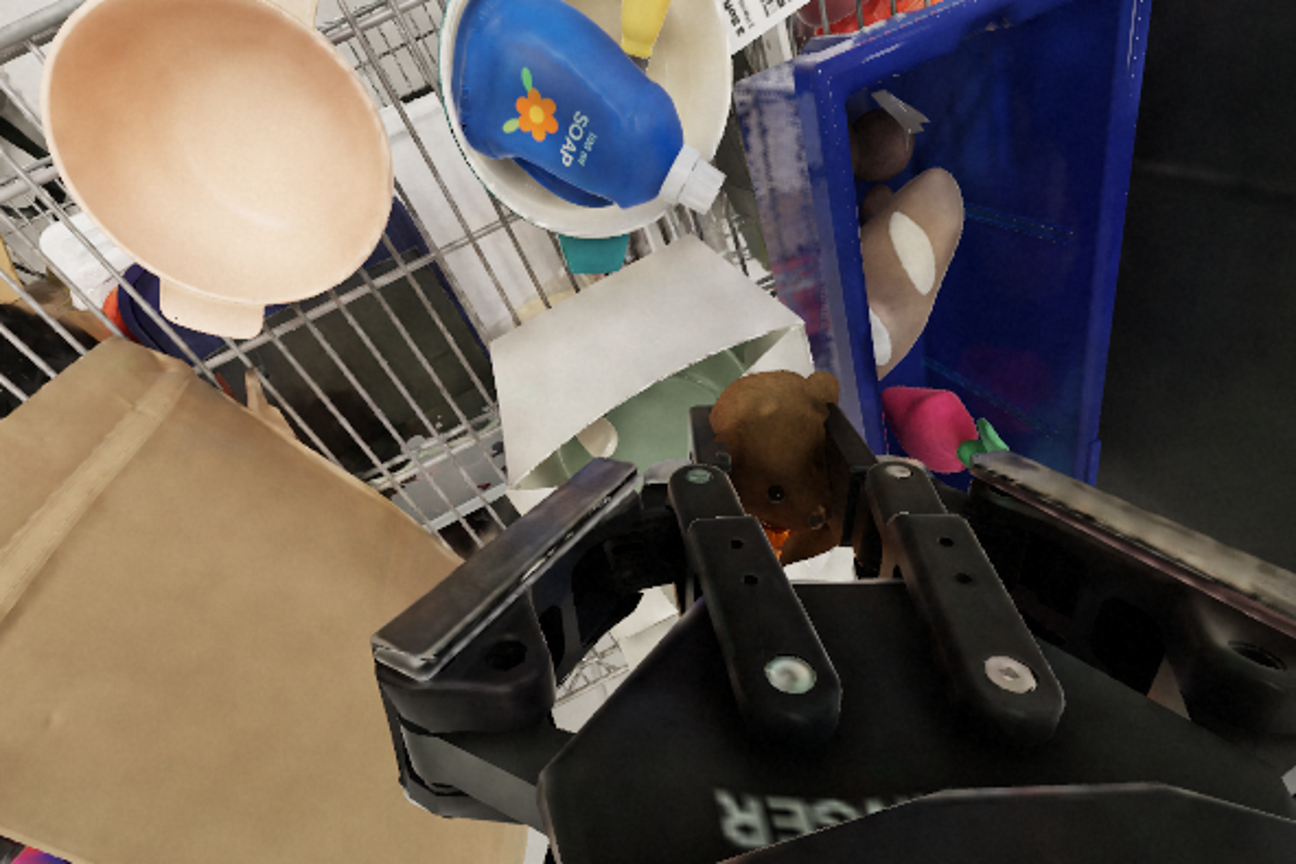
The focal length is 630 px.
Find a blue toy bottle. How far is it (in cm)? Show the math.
Position in the image: (576, 106)
Edge pixels: (455, 40), (720, 187)
Span in the image = sqrt((720 - 455)**2 + (187 - 40)**2) = 303 px
Physical span ~ 12.3 cm
Depth = focal length * physical span / span in the image = 630 * 12.3 / 303 = 25.6 cm
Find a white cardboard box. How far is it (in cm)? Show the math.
Position in the image: (607, 331)
Edge pixels: (501, 424), (770, 294)
Span in the image = sqrt((770 - 501)**2 + (424 - 294)**2) = 299 px
Physical span ~ 13.9 cm
Depth = focal length * physical span / span in the image = 630 * 13.9 / 299 = 29.3 cm
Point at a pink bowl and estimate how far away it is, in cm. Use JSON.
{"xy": [270, 152], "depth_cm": 29.4}
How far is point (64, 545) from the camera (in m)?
0.231
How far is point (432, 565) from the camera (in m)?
0.415
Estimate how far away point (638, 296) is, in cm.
33.0
